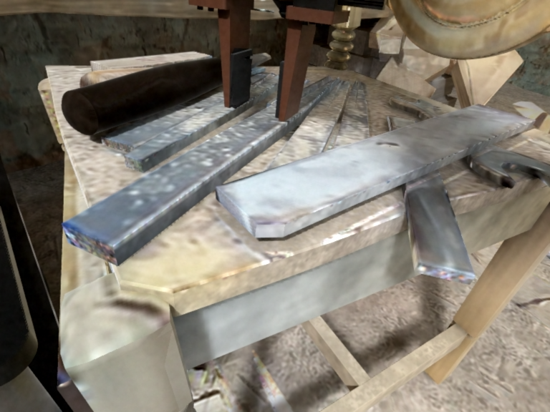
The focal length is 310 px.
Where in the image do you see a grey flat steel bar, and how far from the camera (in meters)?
(398, 151), 0.212 meters

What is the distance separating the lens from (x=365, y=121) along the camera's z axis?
0.285 metres

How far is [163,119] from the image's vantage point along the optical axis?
0.238 metres

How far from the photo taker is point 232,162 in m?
0.184

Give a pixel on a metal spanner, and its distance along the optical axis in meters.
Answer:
[491,156], 0.245 meters

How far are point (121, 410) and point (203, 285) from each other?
0.058 metres

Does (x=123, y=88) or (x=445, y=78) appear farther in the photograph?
(x=445, y=78)

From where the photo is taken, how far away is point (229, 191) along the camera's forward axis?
15.0 centimetres

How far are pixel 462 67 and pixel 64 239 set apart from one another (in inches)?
45.72

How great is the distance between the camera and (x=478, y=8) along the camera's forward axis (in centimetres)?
32.0

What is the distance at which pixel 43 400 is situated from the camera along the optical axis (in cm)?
14.9

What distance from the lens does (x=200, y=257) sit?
13.2 centimetres

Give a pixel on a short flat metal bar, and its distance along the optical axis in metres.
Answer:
(432, 199), 0.181 metres

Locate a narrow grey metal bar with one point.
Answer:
[145,161]

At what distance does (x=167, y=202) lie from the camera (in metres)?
0.143

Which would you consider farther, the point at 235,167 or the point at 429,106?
the point at 429,106

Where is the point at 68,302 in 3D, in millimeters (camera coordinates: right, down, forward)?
(-78, 36, 118)

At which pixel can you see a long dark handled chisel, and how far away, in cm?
[177,86], 24.6 cm

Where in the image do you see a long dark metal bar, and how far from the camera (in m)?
[163, 201], 0.143 m

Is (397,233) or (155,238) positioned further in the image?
(397,233)

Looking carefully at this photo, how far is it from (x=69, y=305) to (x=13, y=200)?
0.296 meters

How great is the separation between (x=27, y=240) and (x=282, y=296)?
0.840ft

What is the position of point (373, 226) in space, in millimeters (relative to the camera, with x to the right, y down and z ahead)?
(52, 11, 165)
